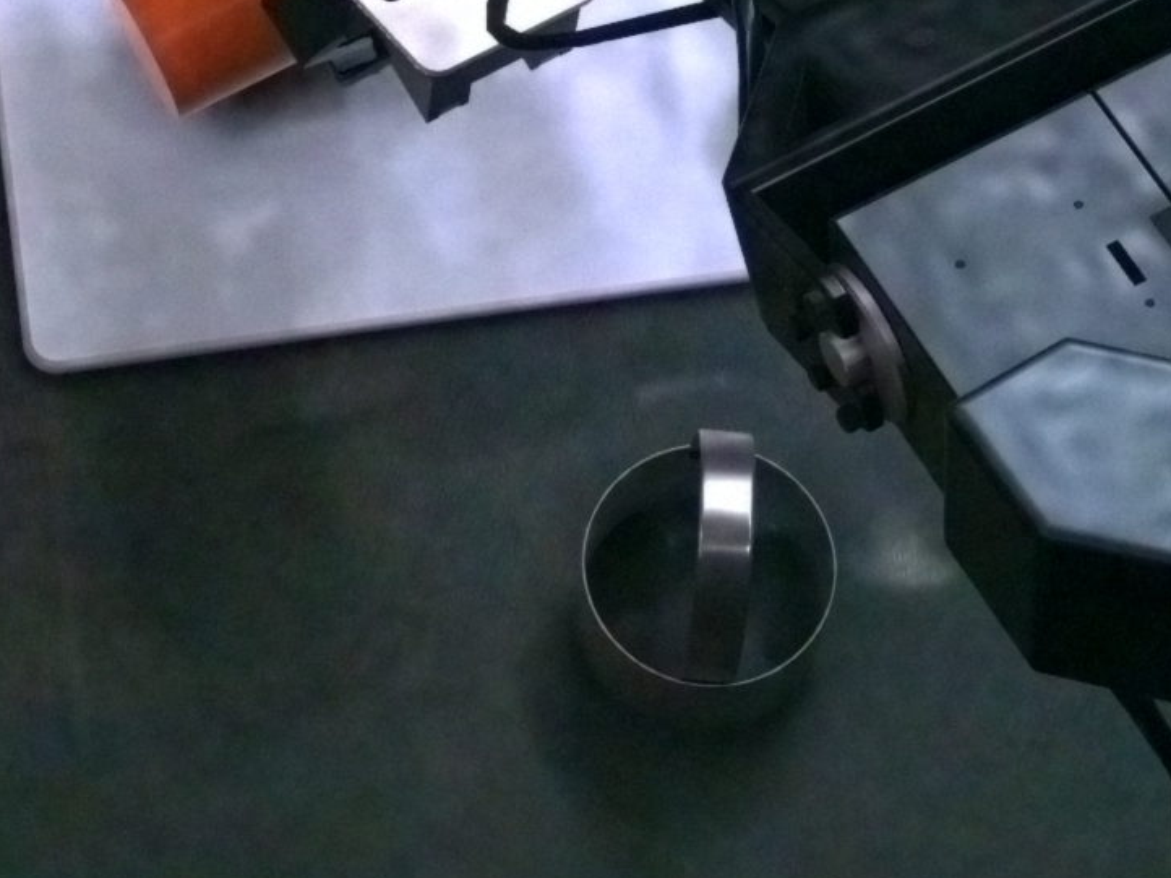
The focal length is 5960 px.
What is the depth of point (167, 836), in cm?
129.6
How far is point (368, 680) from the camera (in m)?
1.309
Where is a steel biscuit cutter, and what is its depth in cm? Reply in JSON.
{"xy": [714, 479], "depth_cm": 125.0}
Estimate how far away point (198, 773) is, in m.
1.301
